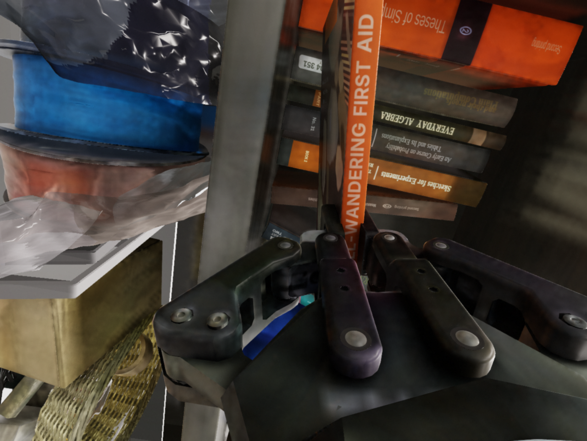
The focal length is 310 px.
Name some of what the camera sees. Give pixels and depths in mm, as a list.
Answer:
- dark grey book [434, 151]: 352 mm
- black algebra book [459, 132]: 336 mm

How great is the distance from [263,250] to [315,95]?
255 millimetres

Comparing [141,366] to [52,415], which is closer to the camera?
[52,415]

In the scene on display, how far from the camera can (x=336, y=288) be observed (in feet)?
0.286

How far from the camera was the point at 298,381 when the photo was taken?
0.068 meters

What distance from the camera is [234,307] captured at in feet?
0.285

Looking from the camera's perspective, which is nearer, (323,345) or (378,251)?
(323,345)

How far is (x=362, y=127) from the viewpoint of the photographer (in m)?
0.128

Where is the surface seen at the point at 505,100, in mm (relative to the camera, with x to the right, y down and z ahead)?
(216, -122, 321)

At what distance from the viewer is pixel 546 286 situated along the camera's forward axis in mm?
97

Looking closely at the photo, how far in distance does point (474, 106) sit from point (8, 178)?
45.5cm

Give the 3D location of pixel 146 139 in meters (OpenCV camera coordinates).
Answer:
(-0.138, -0.075, 0.294)

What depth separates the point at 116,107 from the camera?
0.899ft

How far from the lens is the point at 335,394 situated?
0.065 m

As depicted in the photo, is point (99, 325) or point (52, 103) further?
point (99, 325)

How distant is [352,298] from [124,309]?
0.362 metres

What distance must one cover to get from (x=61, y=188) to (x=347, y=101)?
26.7 centimetres

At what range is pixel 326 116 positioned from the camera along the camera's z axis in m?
0.207
